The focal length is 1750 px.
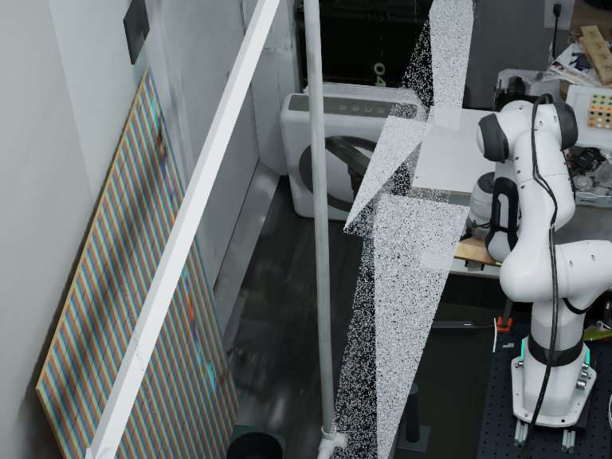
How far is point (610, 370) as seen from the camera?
3902 millimetres

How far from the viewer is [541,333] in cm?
370.2

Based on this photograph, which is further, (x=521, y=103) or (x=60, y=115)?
(x=521, y=103)

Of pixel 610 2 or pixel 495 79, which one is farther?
pixel 495 79

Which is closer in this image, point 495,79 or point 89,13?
point 89,13

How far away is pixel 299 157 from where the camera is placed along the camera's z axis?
5.227m

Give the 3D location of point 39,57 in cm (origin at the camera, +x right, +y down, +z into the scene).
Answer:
(-49.1, -31.7, 321.9)

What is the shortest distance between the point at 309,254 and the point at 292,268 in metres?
0.073

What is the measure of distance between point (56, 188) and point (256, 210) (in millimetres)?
2108

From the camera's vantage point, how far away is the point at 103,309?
359.3 cm

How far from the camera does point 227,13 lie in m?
4.976

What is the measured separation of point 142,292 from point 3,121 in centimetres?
84.8

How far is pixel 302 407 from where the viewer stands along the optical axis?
497.2cm

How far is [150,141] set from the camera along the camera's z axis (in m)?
3.867

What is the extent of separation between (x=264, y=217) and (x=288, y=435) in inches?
33.38

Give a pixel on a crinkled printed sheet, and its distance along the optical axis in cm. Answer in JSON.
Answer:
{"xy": [578, 73], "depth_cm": 470.8}

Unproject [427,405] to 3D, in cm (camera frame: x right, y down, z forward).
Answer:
(27.0, 39.1, 388.4)

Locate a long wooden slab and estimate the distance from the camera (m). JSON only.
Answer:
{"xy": [592, 34], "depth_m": 4.745}

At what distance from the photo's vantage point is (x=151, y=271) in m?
3.905
